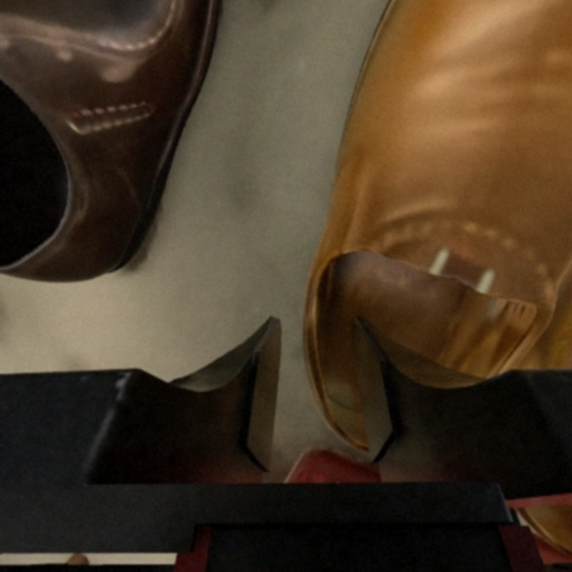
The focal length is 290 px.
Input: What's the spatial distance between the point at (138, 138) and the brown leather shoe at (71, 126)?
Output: 3.1 cm
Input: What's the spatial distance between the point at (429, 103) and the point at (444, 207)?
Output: 4.3 cm
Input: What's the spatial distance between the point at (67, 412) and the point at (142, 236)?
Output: 22.1 cm
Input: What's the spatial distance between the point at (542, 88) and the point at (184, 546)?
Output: 12.6 cm
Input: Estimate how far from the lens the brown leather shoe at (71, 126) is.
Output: 15.7 cm
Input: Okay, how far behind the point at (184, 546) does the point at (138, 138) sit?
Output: 15.5 cm
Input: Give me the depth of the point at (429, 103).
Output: 10.0 cm
